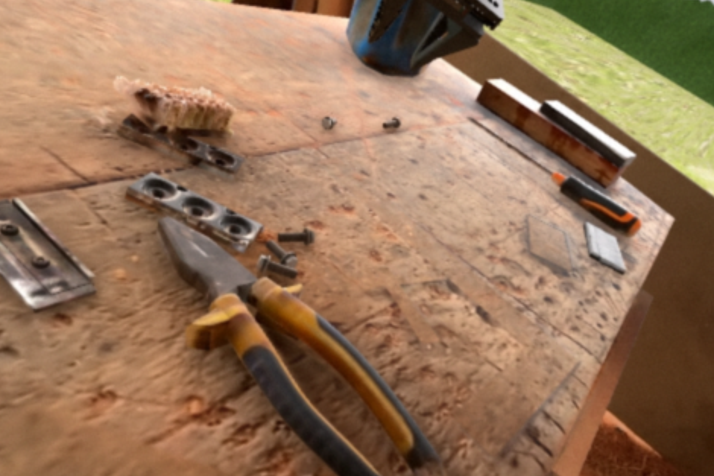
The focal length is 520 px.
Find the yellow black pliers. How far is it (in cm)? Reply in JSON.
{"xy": [304, 324], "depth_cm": 29.4}
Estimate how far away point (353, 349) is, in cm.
29.5
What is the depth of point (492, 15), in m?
0.437
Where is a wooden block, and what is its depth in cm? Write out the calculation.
Location: (496, 102)
Edge pixels: (483, 86), (619, 177)
Span in pixels = √((619 - 483)² + (177 - 86)²) = 164 px
Physical span ≈ 27.0 cm
Distance from the camera = focal length × physical span / span in pixels = 520 × 27.0 / 164 = 85.6 cm
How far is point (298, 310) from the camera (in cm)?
29.7
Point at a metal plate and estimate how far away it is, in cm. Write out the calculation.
Location: (176, 204)
Edge pixels: (133, 183), (254, 239)
Span in pixels = √((254 - 133)² + (239 - 183)²) = 133 px
Physical span ≈ 8.6 cm
Distance from the camera = focal length × physical span / span in pixels = 520 × 8.6 / 133 = 33.6 cm
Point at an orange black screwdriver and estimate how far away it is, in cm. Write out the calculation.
Location: (626, 221)
Edge pixels: (466, 117), (637, 231)
Span in pixels = √((637 - 466)² + (231 - 117)²) = 206 px
Physical span ≈ 29.2 cm
Distance from the camera = focal length × physical span / span in pixels = 520 × 29.2 / 206 = 73.7 cm
